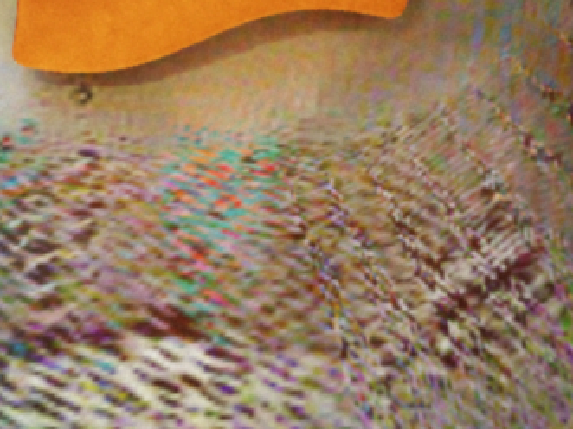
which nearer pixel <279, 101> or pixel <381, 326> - Pixel <381, 326>
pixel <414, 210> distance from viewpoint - 228 mm
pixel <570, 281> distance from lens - 191 mm
